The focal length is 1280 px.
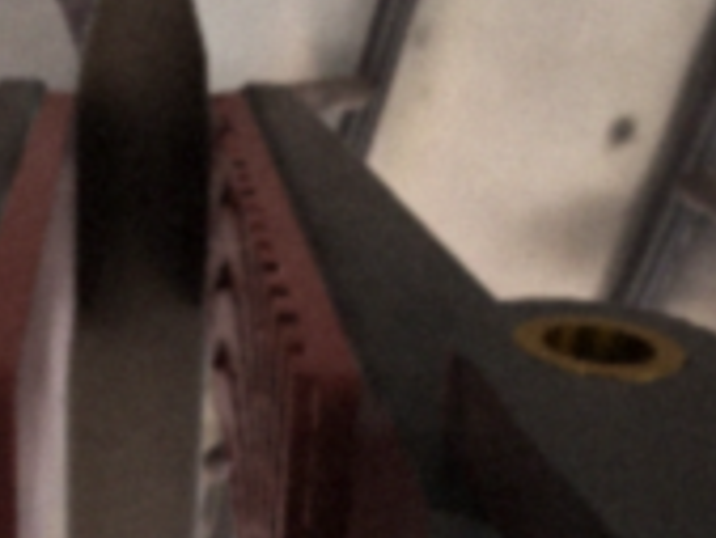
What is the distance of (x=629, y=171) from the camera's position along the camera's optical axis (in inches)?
9.91

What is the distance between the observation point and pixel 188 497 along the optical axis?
0.431 feet

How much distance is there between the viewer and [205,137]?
0.122m

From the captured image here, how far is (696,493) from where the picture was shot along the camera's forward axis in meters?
0.039

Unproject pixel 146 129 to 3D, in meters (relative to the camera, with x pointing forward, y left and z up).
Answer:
(0.117, 0.019, 0.013)

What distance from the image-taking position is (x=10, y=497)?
0.058 m

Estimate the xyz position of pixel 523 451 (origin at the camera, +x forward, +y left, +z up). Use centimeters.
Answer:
(4.2, -0.5, -0.6)

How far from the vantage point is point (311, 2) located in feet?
0.808

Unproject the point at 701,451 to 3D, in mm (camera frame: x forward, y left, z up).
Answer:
(42, -10, -6)

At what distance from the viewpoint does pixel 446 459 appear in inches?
1.95

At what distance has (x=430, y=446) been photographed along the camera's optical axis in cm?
5.1

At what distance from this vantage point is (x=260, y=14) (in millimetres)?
248
